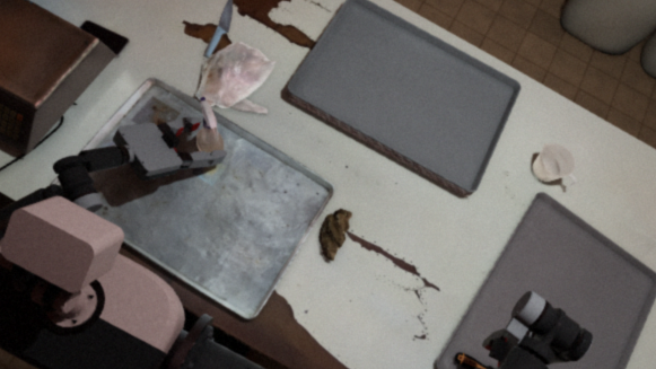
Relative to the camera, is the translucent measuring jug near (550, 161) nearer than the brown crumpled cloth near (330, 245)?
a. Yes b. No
b.
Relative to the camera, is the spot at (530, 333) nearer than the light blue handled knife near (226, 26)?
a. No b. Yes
b.
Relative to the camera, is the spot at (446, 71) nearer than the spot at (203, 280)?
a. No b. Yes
a.
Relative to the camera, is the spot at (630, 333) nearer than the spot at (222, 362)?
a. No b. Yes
a.
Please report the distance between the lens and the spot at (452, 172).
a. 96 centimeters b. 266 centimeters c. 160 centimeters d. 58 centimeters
c.
